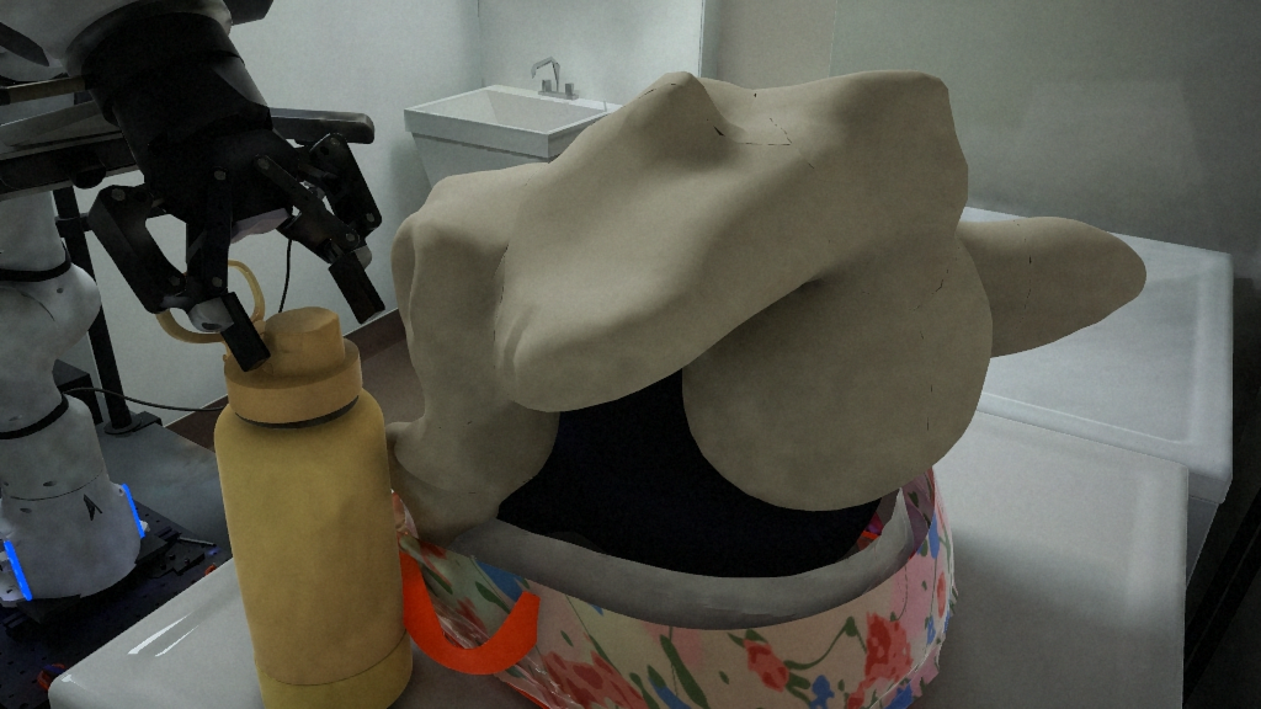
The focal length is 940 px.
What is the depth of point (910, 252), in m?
0.48
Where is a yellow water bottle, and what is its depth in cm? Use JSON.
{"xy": [333, 580], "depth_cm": 51.9}
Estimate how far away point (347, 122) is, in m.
1.33
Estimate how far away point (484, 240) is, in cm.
43.4
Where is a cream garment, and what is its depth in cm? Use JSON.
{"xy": [632, 249], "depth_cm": 38.9}
